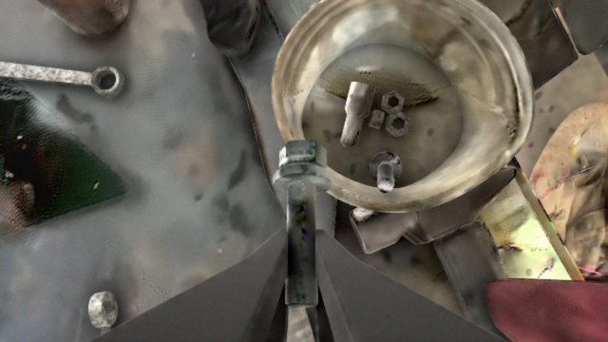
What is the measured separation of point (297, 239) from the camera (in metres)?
0.112

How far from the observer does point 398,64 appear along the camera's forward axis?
24.1cm

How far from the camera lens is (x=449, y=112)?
238mm

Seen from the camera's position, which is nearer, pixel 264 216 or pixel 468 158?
pixel 468 158

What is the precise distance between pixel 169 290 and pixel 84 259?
0.194 feet

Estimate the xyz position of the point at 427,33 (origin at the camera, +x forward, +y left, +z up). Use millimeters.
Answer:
(221, -64, 72)

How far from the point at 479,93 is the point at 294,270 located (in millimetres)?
157

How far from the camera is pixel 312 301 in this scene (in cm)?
10.6

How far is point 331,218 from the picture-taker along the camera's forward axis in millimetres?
263

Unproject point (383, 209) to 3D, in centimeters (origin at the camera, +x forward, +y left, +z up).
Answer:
(18.6, -3.5, -1.7)

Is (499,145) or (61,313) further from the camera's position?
(61,313)

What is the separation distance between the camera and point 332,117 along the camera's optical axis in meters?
0.241

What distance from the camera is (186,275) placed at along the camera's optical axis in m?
0.270

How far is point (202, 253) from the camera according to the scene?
27.2 cm

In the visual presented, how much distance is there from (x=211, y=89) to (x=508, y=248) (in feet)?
0.730

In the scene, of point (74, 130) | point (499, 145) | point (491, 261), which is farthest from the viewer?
point (74, 130)

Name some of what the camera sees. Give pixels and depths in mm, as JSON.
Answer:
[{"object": "metal nut", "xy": [388, 96], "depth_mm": 232}, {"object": "dark bolt", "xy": [300, 179], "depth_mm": 118}, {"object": "long thin spanner", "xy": [105, 307], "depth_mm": 264}, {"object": "silver wrench", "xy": [46, 77], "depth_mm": 282}, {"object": "stepped metal cylinder", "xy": [361, 94], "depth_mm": 226}, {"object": "small steel nut", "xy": [390, 119], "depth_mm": 232}]

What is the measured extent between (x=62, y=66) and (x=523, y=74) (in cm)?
28.5
